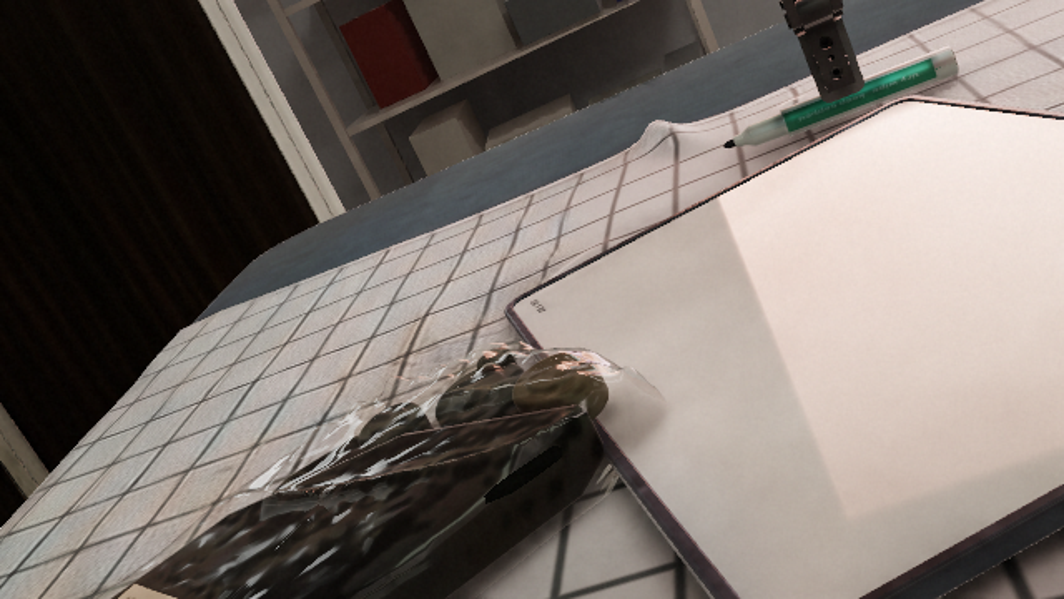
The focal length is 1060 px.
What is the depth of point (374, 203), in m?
0.94
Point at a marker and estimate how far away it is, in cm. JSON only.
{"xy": [908, 72], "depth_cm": 53.7}
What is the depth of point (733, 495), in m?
0.28
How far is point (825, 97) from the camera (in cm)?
52.8
